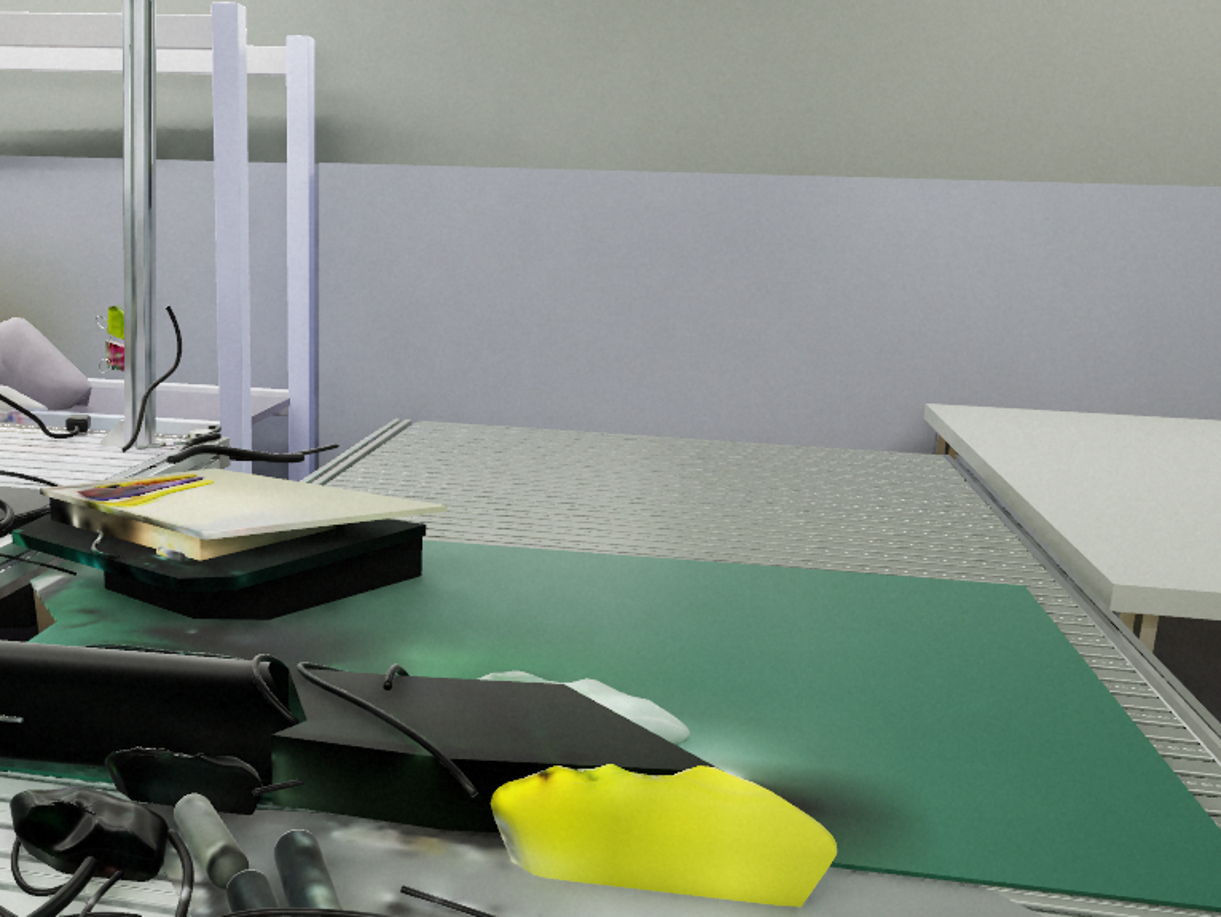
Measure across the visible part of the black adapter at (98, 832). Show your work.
Actual span ≈ 9.2 cm
Edge pixels: (12, 824), (167, 840)
Apparent span = √((167 - 12)² + (840 - 824)²) = 156 px
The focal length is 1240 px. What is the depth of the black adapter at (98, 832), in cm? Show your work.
Depth = focal length × actual span / apparent span = 1240 × 9.2 / 156 = 73.1 cm
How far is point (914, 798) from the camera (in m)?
0.805
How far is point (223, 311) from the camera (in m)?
2.353
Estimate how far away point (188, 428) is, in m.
2.428
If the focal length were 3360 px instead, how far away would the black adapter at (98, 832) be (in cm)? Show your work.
Depth = focal length × actual span / apparent span = 3360 × 9.2 / 156 = 198.2 cm
